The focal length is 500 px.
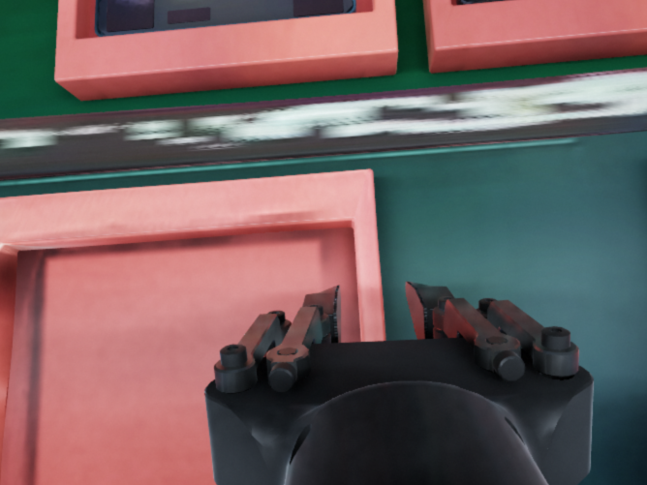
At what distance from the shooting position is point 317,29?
0.978 feet

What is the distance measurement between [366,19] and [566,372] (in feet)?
0.802

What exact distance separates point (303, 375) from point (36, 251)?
0.822ft

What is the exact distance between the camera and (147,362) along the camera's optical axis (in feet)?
0.950

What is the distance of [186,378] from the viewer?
0.938ft

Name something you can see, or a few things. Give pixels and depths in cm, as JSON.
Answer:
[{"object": "red tray", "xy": [558, 25], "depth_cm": 28.3}]

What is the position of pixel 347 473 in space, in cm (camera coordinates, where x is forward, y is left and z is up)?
(7.3, -0.3, -3.3)

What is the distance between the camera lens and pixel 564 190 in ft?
0.960

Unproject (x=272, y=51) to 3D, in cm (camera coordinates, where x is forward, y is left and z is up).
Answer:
(29.9, 3.0, 11.3)

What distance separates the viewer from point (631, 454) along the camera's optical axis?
0.875ft

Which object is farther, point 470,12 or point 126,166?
point 126,166

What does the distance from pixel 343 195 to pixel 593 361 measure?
16.6 cm

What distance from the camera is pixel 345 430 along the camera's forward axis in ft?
0.277

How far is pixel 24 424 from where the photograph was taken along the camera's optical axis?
0.291 metres

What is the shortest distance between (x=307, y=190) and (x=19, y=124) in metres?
0.204

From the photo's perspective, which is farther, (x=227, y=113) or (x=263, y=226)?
(x=227, y=113)

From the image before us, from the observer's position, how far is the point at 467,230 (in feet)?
0.967

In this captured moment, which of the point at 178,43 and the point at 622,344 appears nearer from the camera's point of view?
the point at 622,344
